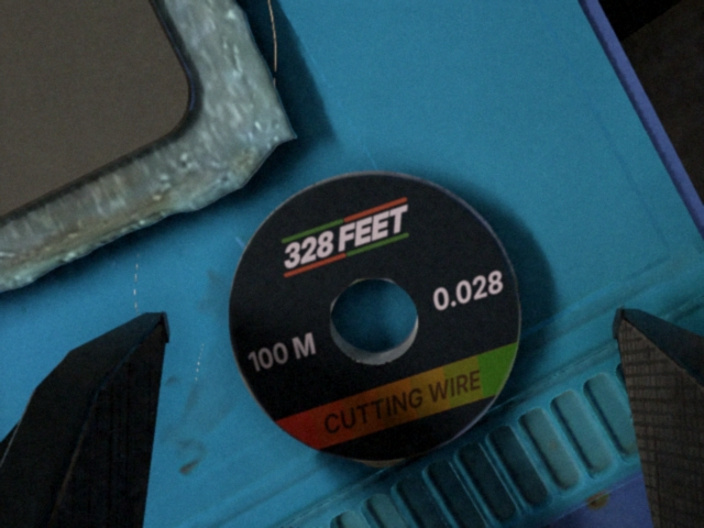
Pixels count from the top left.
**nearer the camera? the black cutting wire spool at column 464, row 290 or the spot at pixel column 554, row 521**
The black cutting wire spool at column 464, row 290.

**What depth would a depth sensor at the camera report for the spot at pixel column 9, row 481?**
7.8 cm.

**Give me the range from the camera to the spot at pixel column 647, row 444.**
Maybe 10.6 cm.

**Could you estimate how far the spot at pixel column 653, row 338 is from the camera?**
10.5 cm or so.

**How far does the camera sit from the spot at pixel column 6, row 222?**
About 13.0 cm from the camera.

